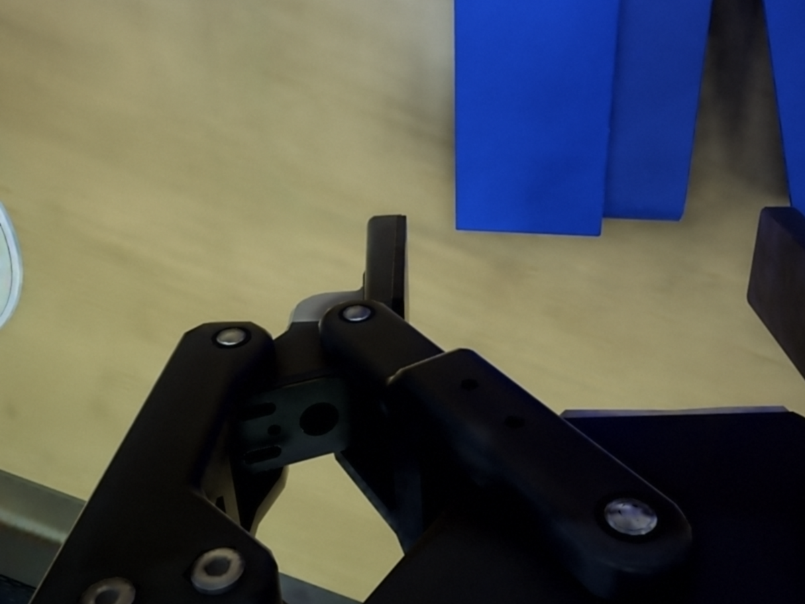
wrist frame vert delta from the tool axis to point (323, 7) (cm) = up by 3.7
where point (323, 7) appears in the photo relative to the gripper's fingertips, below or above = above
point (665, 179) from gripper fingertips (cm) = 4.2
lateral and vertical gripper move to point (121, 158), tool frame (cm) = left by 13.0, down by 1.1
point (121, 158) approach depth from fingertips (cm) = 8.9
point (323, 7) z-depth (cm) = 22.7
